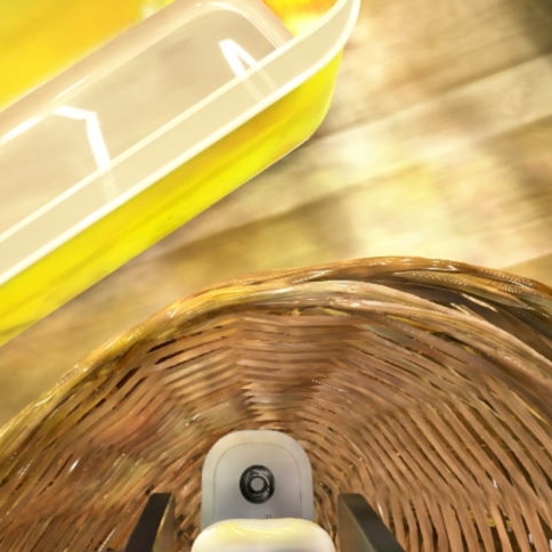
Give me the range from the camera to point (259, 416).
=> 13.5 cm
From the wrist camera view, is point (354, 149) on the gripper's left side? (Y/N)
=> N
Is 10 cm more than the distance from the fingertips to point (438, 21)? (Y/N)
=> N
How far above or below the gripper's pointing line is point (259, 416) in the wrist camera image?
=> 2.6 cm up
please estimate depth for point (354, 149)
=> 17.8 cm
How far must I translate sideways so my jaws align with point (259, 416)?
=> 0.2 cm to the right
